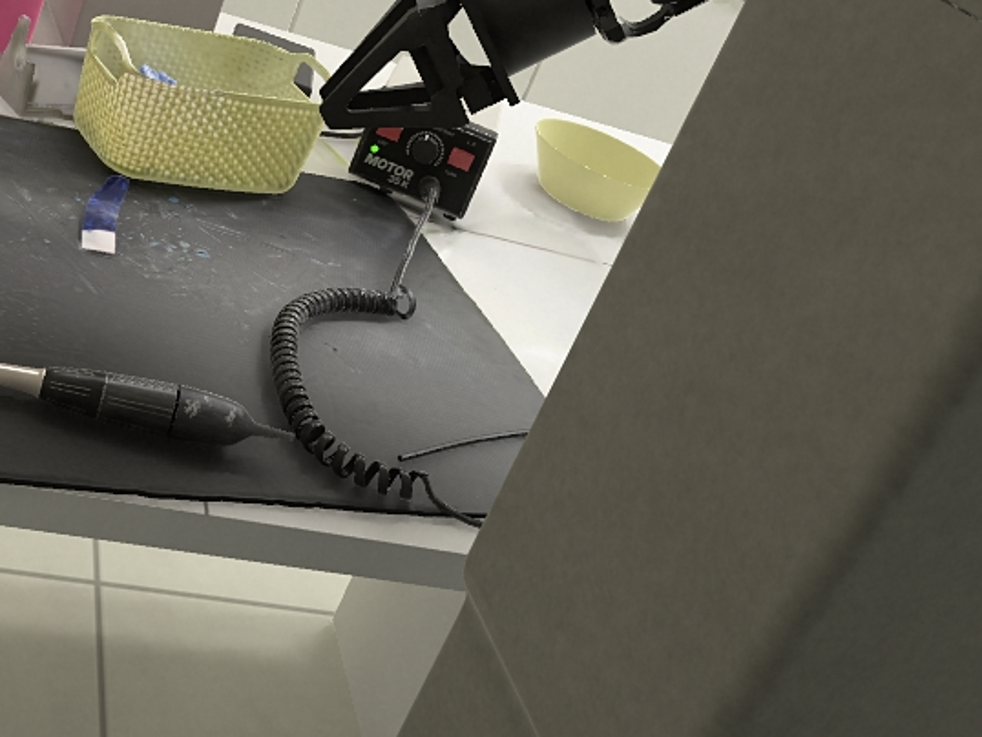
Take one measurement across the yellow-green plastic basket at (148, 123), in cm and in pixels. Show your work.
True span ≈ 17.7 cm
Opposite edges: (78, 89), (321, 129)
Span in pixels = √((321 - 78)² + (129 - 89)²) = 246 px
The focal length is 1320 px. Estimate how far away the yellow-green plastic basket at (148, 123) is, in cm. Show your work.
Distance = focal length × true span / span in pixels = 1320 × 17.7 / 246 = 95.0 cm
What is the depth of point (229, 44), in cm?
103.3
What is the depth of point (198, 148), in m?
0.929
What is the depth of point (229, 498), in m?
0.652
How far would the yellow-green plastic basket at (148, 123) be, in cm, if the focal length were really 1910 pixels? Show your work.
Distance = focal length × true span / span in pixels = 1910 × 17.7 / 246 = 137.4 cm
